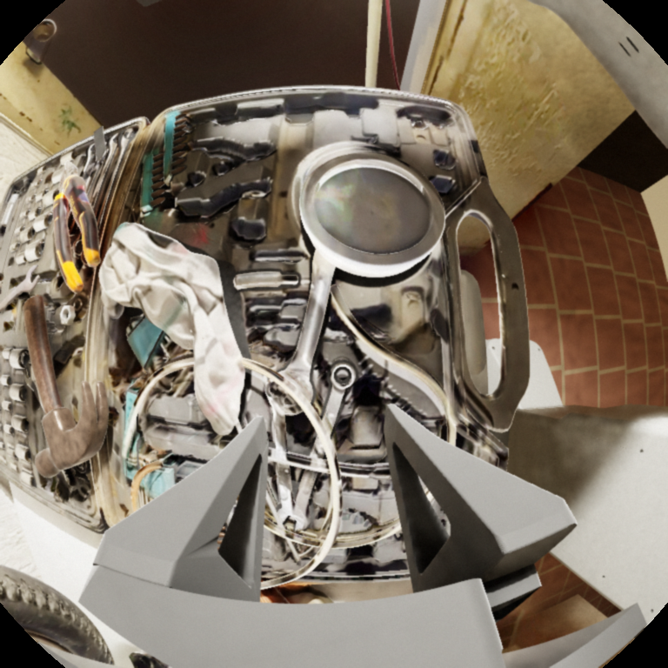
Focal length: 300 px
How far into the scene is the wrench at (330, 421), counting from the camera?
~19.7 centimetres
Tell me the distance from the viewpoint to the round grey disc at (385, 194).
~19.7 centimetres
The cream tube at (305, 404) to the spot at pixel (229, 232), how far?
~15.0 centimetres
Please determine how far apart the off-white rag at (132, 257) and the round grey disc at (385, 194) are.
~18.6 centimetres
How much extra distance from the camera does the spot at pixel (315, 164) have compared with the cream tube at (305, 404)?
~4.2 centimetres
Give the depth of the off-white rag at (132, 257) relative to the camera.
~16.6 centimetres
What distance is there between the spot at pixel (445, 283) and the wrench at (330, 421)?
~12.9 centimetres
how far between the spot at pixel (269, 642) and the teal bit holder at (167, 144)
~35.5 centimetres
